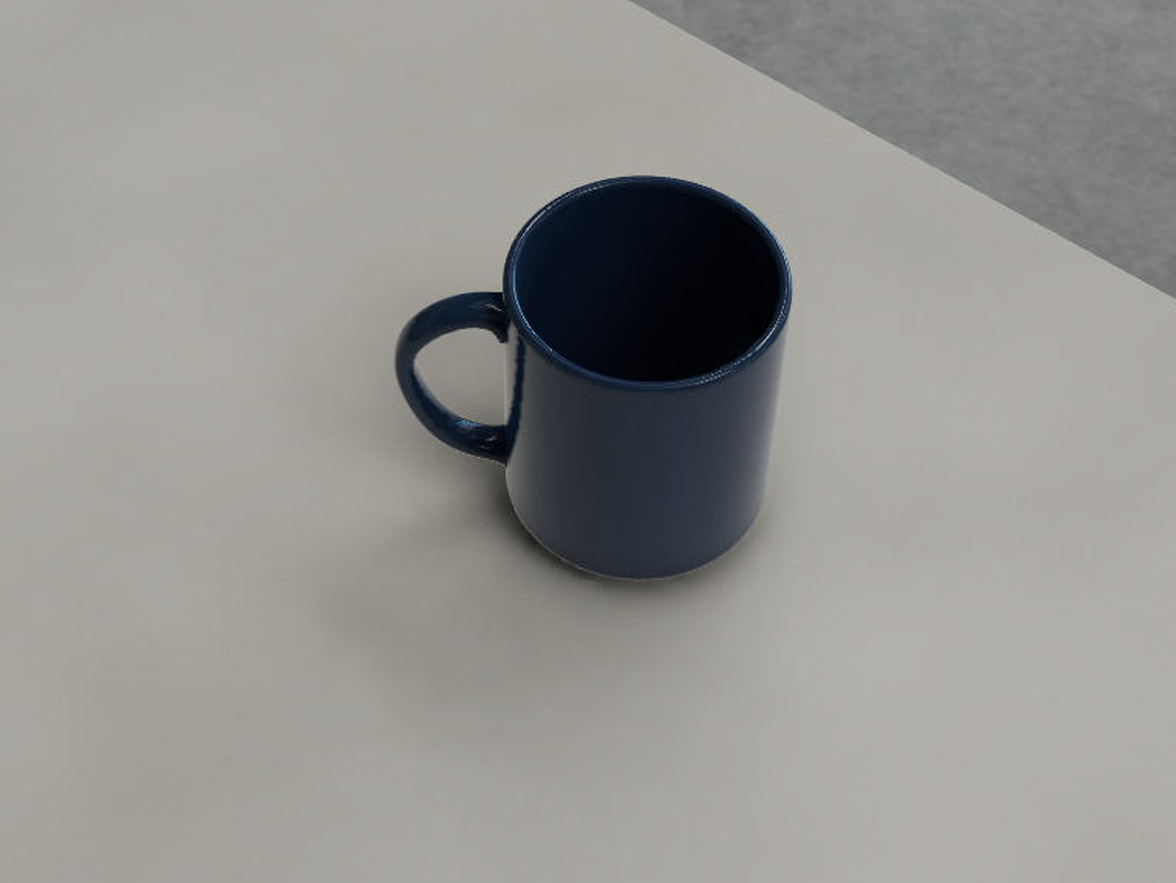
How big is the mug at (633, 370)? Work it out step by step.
Physical span ≈ 11.2 cm
Endpoints: (509, 495), (772, 232)
Span in the image = √((772 − 509)² + (495 − 232)²) = 372 px
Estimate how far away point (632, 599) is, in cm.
64.3
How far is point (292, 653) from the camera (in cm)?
63.1
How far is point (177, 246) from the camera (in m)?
0.736
